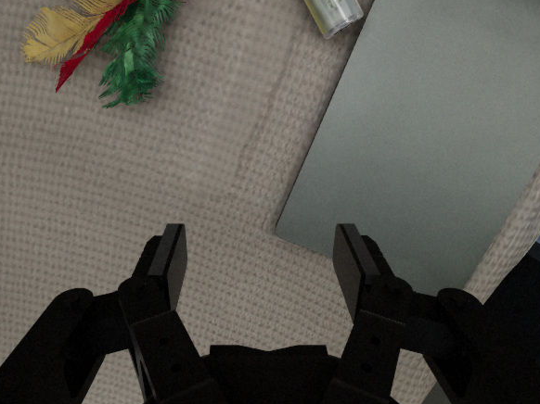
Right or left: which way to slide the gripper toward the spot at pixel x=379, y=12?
Right.
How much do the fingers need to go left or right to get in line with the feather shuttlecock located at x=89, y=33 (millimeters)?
Left by 134 millimeters.
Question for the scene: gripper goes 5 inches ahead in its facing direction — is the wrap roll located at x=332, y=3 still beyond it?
Yes.
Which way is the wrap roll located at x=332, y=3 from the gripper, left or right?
Right.
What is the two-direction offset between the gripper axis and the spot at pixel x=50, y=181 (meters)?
Left by 0.23 meters, down by 0.08 meters.
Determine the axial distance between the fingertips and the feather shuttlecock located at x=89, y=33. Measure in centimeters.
20 centimeters.
